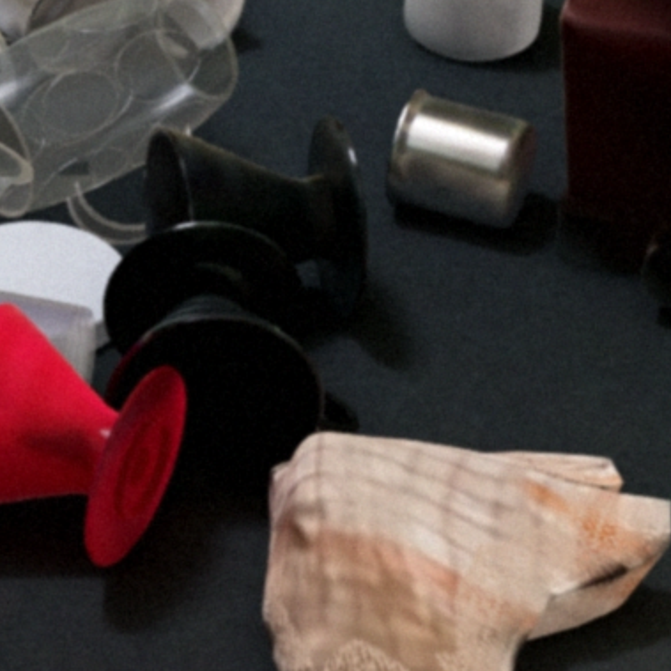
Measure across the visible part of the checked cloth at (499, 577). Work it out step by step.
Physical size: about 14.8 cm
Opposite edges: (267, 565), (637, 585)
Size in pixels = sqrt((637 - 267)^2 + (585 - 565)^2) = 371 px
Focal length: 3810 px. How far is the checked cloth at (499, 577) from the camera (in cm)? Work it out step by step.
Depth = focal length * physical size / size in pixels = 3810 * 14.8 / 371 = 152.0 cm
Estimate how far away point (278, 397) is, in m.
1.567
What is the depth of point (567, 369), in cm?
163.3
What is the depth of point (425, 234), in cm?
171.2
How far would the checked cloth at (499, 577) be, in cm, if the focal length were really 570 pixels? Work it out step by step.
Depth = focal length * physical size / size in pixels = 570 * 14.8 / 371 = 22.7 cm
